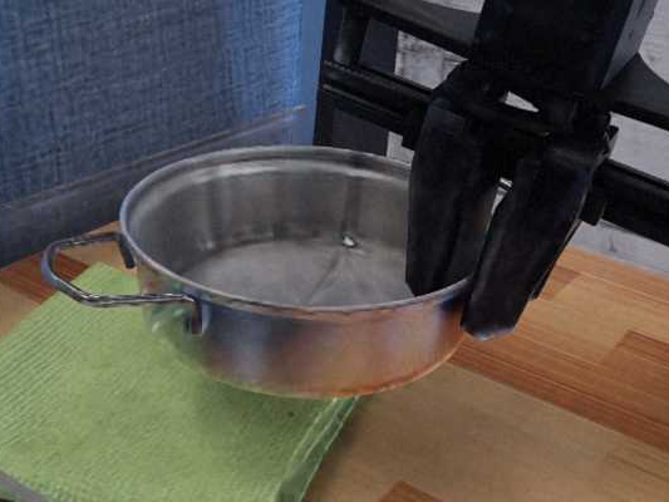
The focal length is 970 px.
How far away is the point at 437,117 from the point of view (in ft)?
0.696

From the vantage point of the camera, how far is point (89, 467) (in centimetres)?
24.6

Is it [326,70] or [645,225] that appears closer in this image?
[645,225]

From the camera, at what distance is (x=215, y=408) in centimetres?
27.1

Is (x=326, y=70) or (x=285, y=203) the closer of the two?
(x=326, y=70)

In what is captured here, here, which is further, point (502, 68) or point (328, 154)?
point (328, 154)

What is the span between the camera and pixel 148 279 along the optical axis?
23.4 cm

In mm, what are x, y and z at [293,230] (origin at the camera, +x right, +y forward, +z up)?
(-13, 302, 6)

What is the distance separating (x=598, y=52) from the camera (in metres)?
0.194

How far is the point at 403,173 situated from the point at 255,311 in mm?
93

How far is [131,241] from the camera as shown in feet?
0.758

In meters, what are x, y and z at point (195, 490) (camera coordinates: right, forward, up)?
(-0.034, 0.240, -0.059)

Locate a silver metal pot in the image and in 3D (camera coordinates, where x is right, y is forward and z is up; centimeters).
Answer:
[310,265], at (-0.7, 28.8, -0.4)

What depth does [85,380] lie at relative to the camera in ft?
0.917

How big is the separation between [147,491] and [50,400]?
48 mm

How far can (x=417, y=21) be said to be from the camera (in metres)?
0.214

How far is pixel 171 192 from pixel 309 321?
0.078m

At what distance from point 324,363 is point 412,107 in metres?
0.062
